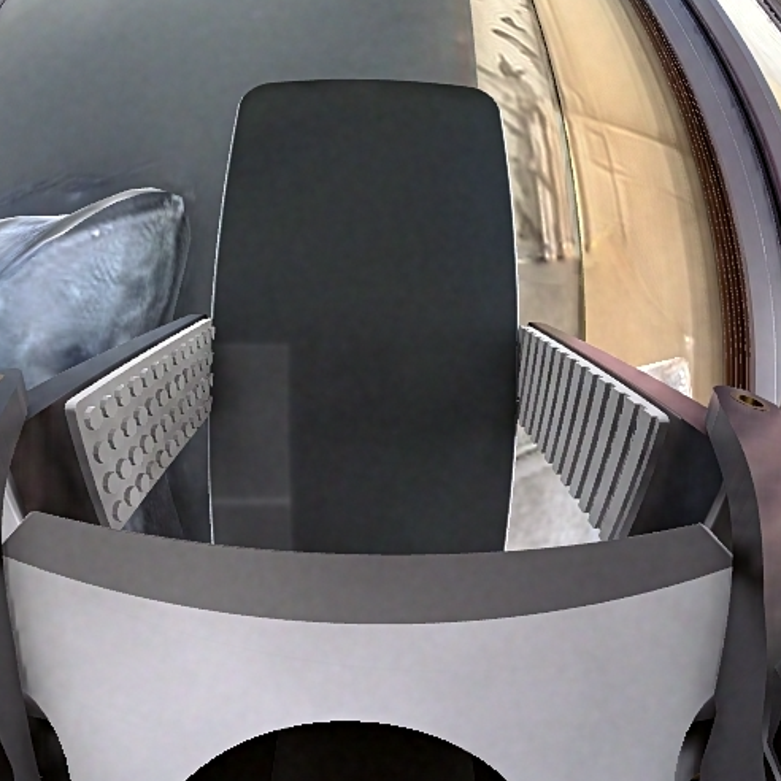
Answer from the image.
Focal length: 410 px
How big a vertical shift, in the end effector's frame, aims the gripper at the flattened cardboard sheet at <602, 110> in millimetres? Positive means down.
-142
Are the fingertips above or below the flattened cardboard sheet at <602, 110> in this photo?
Below
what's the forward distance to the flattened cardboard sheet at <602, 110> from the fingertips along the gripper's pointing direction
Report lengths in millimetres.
163
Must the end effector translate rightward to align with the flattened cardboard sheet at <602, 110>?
Yes
